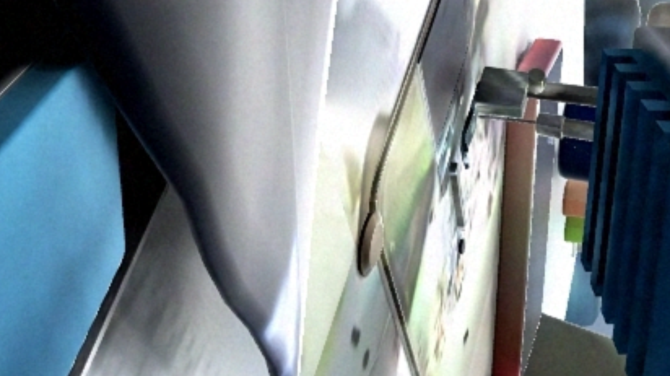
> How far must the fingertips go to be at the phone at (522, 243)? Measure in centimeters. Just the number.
40.1
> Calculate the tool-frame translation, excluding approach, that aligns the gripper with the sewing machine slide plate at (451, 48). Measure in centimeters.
2.9 to the right; 6.7 down
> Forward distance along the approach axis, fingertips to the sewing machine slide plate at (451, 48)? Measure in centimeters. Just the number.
23.5
